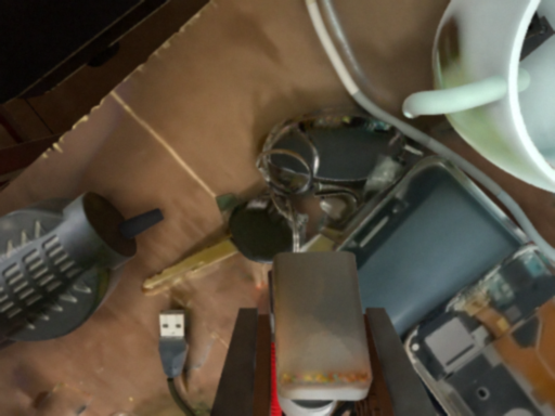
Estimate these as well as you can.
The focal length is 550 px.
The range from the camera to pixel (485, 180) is 25.1 cm.
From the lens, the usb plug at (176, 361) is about 27.2 cm away.
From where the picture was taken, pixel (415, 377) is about 10.5 cm away.
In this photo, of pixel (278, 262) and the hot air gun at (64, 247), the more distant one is the hot air gun at (64, 247).
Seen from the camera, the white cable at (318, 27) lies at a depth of 23.1 cm.
